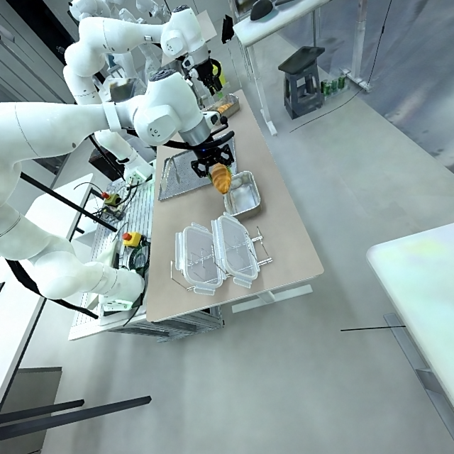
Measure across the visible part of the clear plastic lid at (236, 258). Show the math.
Physical size ≈ 23.3 cm
Opposite edges: (223, 212), (244, 286)
Apparent size = √((244 - 223)² + (286 - 212)²) = 77 px
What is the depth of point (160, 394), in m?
1.34
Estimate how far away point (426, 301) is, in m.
0.45
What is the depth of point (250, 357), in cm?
125.5
